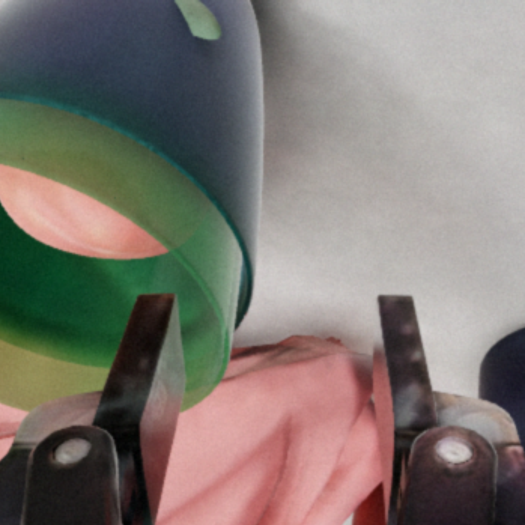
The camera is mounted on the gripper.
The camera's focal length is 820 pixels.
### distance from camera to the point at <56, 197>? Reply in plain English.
The estimated depth of the point at <56, 197> from the camera is 157 mm.

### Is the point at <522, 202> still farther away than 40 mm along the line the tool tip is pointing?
yes

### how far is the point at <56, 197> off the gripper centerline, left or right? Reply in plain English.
The side-to-side move that centers the gripper on the point at <56, 197> is 43 mm left.

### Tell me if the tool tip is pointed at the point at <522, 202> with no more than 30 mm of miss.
no

